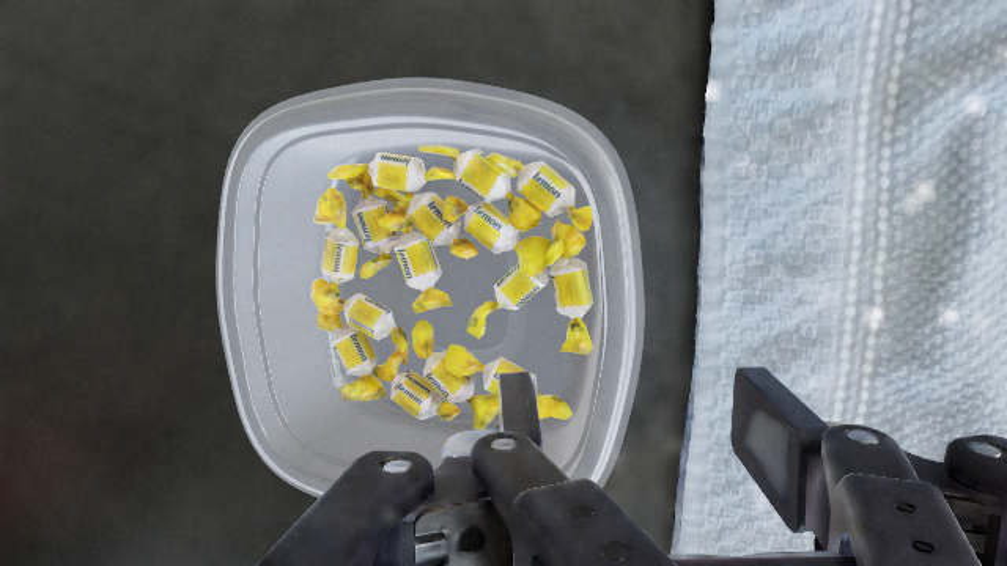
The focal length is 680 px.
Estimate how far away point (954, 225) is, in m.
0.242
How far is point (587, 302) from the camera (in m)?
0.281
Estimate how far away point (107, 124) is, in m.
0.347
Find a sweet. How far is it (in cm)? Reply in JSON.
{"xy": [504, 238], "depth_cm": 28.5}
